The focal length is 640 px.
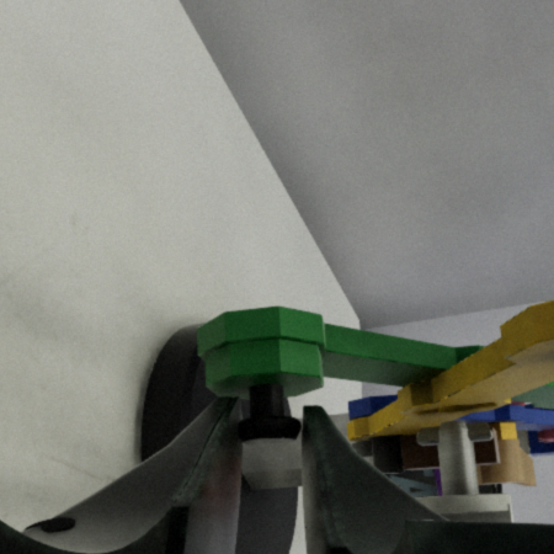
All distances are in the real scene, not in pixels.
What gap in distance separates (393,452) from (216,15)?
17.97 inches

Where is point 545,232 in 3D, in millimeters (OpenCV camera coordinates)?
(332, -49, 829)

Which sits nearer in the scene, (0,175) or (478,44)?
(0,175)

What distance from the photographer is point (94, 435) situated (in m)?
0.325

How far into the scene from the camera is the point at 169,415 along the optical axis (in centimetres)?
35.4

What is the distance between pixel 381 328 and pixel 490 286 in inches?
7.30

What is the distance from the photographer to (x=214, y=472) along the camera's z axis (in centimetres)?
10.6

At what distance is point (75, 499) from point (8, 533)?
0.290m

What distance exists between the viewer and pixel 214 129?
0.563 m

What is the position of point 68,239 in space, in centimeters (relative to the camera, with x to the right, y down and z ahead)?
(-11.0, -1.8, 34.1)

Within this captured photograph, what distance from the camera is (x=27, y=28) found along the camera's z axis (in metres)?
0.347

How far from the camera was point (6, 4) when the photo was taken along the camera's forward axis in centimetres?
33.6

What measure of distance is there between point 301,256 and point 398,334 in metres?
0.348

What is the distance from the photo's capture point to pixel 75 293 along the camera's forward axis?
0.336 metres

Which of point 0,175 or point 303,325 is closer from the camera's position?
point 303,325

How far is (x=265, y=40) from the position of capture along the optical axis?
60.4cm
